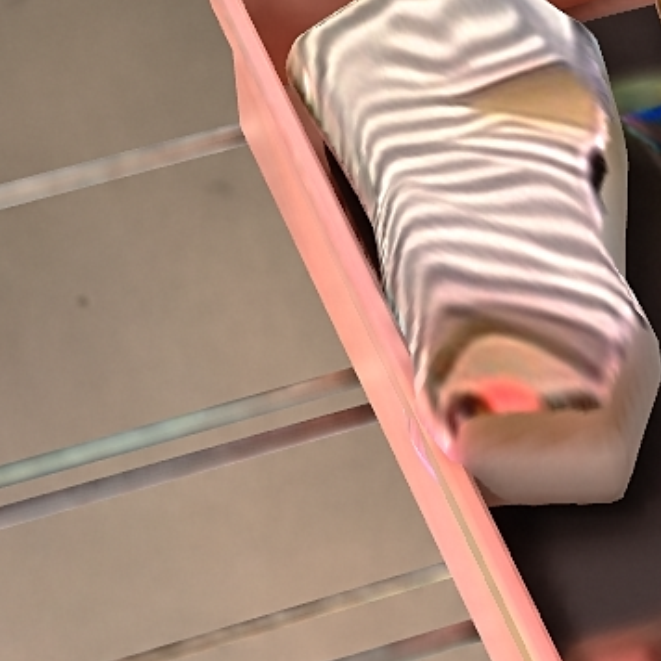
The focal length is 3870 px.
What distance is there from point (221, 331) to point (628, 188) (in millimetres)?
1106

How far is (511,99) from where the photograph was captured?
1.347 metres

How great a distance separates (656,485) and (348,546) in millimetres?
1098

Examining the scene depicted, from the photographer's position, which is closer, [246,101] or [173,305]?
[246,101]

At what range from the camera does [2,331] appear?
8.137ft

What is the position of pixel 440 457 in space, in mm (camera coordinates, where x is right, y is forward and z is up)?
(36, 1257, -41)

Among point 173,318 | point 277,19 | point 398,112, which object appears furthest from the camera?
point 173,318

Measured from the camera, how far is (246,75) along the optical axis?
1373 millimetres

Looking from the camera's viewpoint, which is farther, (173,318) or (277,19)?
(173,318)

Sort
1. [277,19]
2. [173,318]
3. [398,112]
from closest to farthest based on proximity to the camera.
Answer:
[398,112] < [277,19] < [173,318]

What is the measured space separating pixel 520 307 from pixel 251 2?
20.9 cm

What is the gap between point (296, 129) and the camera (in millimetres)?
1345

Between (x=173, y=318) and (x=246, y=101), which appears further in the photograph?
(x=173, y=318)

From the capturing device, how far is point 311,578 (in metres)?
2.366

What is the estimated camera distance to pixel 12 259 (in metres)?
2.516

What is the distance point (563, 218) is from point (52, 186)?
0.233m

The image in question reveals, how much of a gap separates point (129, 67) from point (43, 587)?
42.2cm

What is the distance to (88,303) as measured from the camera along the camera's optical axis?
8.182ft

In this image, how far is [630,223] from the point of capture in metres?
1.379

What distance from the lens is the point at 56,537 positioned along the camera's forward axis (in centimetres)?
238.4

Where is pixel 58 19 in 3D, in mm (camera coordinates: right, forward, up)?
(-186, 2643, 213)

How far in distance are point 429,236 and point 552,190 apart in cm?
4.5

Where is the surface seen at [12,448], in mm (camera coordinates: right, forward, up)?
(-200, 2425, -74)
